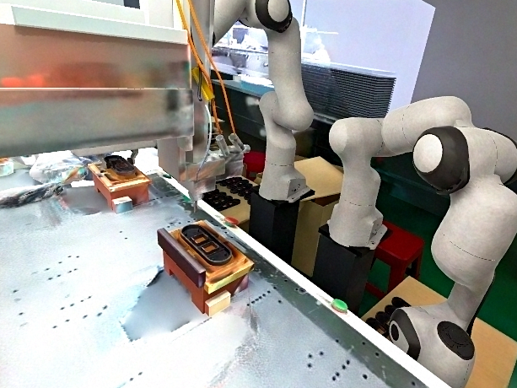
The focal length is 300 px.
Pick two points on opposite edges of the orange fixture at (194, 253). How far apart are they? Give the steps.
Physical size: about 18.0 cm
Edges: (172, 230), (234, 295)
Apparent size = sqrt((234 - 172)^2 + (295 - 230)^2) = 90 px
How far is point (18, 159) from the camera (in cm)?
90.3
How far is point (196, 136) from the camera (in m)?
0.499
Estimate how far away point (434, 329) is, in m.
0.567
